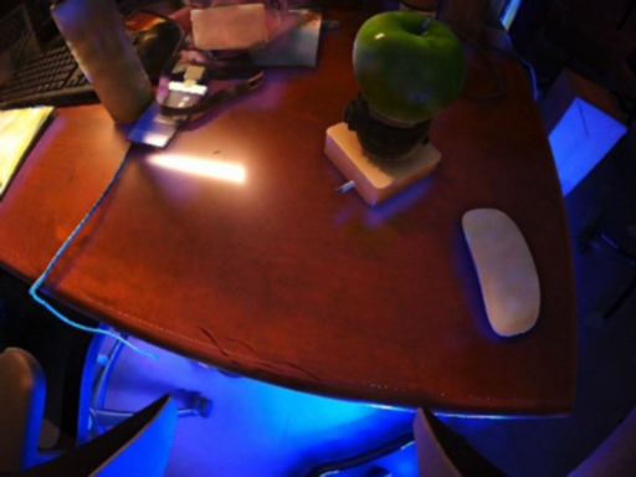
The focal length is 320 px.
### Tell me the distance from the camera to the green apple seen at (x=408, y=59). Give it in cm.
about 15.4 cm

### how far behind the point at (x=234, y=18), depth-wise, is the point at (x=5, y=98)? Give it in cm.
about 6.2 cm

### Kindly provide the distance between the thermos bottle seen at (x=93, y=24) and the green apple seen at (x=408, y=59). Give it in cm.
about 28.9 cm

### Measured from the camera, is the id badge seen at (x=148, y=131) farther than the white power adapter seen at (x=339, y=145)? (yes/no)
yes

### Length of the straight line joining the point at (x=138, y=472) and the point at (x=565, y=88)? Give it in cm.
about 60.0 cm

